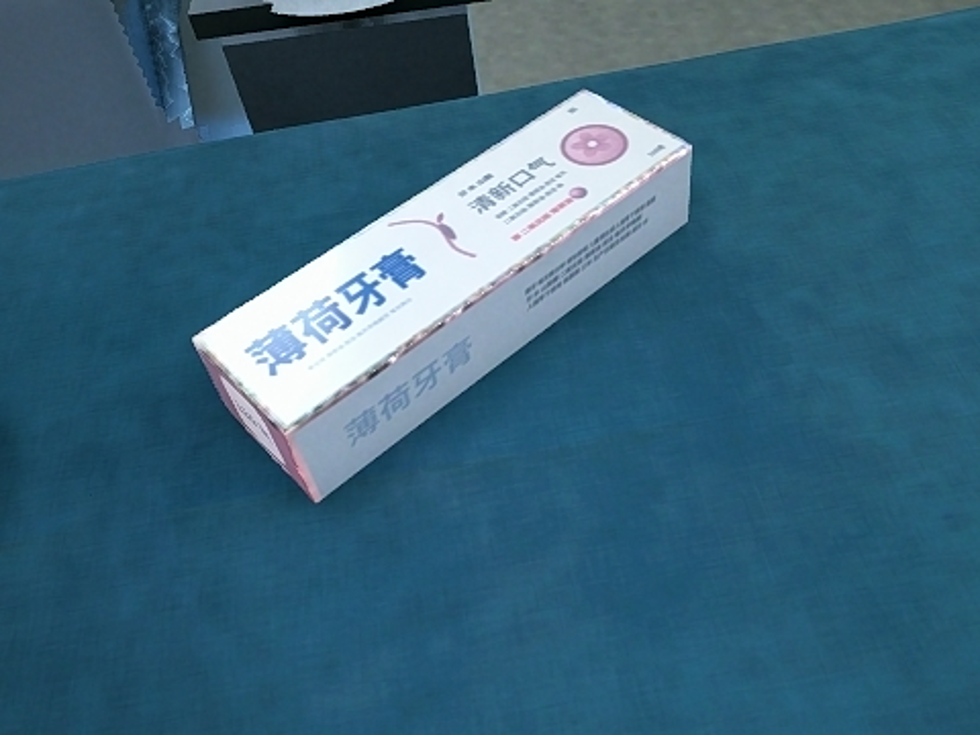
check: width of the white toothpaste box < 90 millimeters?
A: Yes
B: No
A
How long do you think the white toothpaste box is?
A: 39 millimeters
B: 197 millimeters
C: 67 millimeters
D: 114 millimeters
B
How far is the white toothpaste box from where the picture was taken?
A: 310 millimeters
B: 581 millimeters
A
